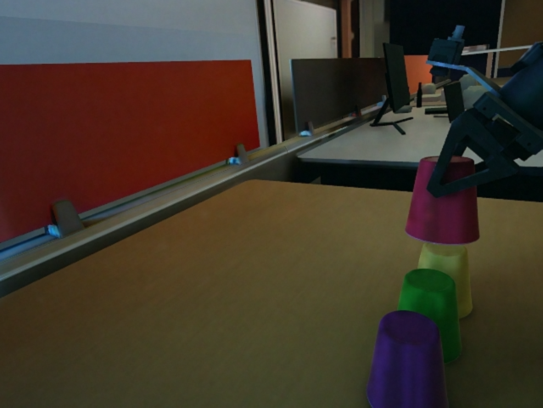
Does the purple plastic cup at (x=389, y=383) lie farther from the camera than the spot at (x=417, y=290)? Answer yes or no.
No
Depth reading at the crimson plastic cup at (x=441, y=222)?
362 millimeters
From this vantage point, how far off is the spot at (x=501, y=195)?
1292 millimeters
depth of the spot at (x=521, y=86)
300 millimeters
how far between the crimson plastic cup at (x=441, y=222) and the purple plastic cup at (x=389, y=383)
165 millimeters
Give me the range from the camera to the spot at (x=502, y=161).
298 millimeters
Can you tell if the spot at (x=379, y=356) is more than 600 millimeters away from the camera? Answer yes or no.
No
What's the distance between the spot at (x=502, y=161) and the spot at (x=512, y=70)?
88 millimeters
